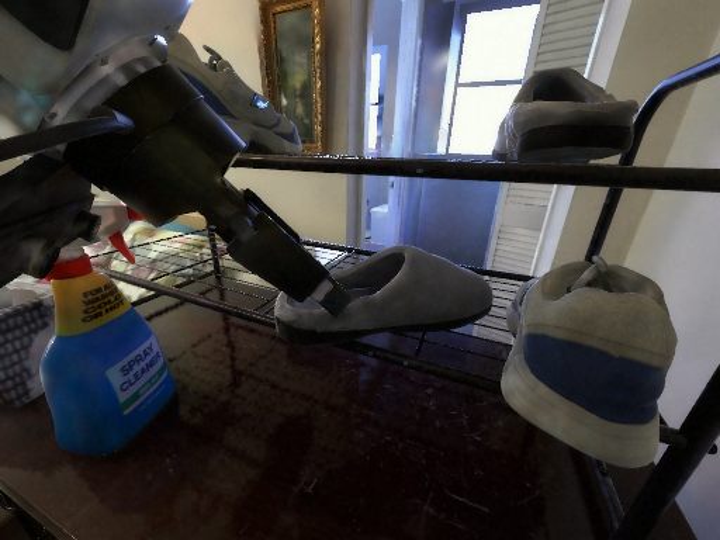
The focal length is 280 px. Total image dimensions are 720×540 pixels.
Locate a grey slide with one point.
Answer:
(549, 116)

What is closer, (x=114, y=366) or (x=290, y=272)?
(x=290, y=272)

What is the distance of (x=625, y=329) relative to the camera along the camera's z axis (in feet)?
0.515

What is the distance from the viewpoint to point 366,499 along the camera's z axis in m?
0.287

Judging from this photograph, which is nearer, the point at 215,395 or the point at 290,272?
the point at 290,272

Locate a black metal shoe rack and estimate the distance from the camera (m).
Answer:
[688,179], 0.155 m

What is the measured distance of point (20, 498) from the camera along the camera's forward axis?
0.280 metres

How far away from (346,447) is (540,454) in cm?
23.0

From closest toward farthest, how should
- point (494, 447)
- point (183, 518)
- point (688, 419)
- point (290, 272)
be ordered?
point (290, 272), point (688, 419), point (183, 518), point (494, 447)

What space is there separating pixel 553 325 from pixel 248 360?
441mm

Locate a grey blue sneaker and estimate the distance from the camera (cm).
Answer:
[584,384], 16.9 cm

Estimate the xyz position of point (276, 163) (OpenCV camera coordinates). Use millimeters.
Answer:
(-74, -94, 252)

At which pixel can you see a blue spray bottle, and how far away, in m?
[85,360], 0.288 m

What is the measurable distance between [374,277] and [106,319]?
0.304m

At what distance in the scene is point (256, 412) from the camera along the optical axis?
379 millimetres

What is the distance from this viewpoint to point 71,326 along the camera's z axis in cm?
28.9

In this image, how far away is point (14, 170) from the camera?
0.121 m

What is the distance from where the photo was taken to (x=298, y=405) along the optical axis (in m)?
0.392

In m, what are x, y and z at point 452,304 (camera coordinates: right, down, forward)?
(0.097, 0.036, 0.298)

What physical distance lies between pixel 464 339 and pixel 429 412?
20.2cm

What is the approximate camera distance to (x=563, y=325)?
0.588ft
